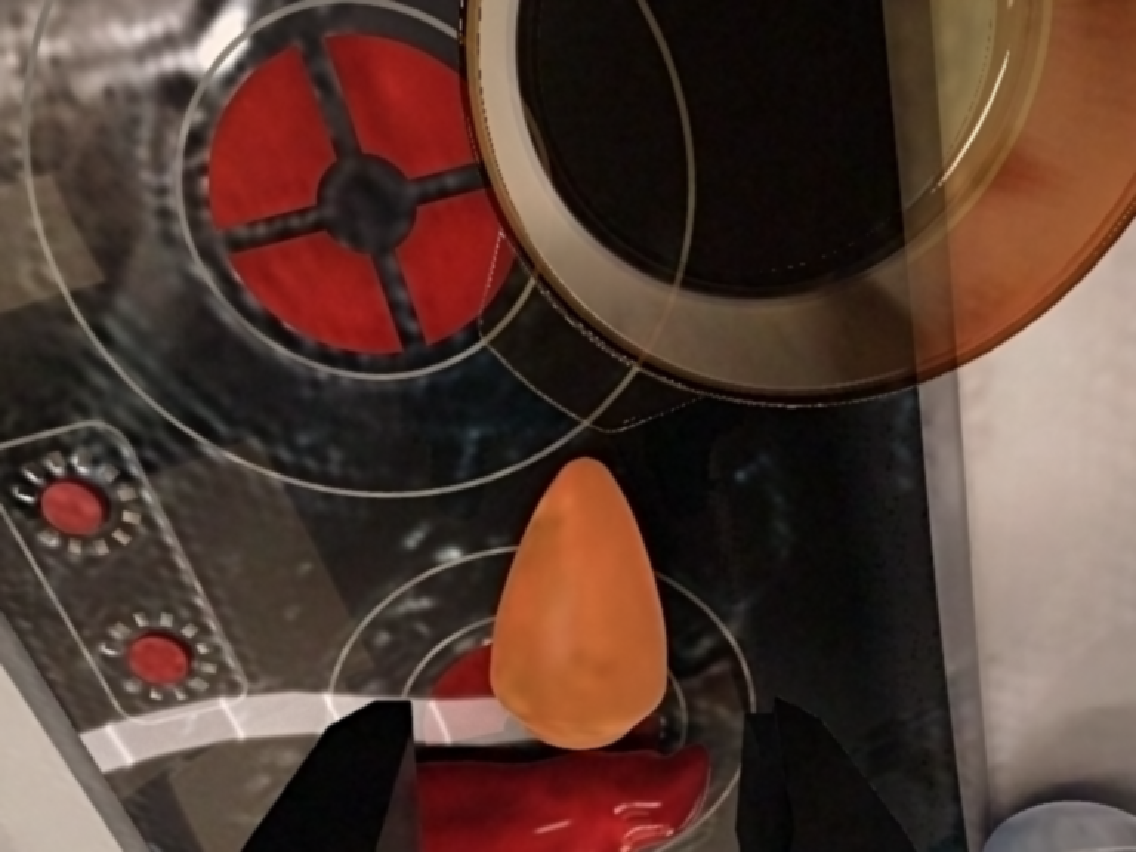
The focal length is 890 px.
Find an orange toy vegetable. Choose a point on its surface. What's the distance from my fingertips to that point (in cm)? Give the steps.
Where the fingertips would meet: pixel (580, 748), depth ≈ 13.4 cm
Orange toy vegetable: pixel (605, 638), depth ≈ 14.7 cm
Ahead = object depth - fingertip depth = 14.7 - 13.4 = 1.3 cm
Right of the fingertips ≈ 0.4 cm
Down from the fingertips ≈ -1.4 cm
Distance = √(ahead² + right² + down²) = √(1.3² + 0.4² + (-1.4)²) = 2.0 cm
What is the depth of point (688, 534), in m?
0.171
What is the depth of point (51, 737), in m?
0.191
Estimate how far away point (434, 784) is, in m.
0.180
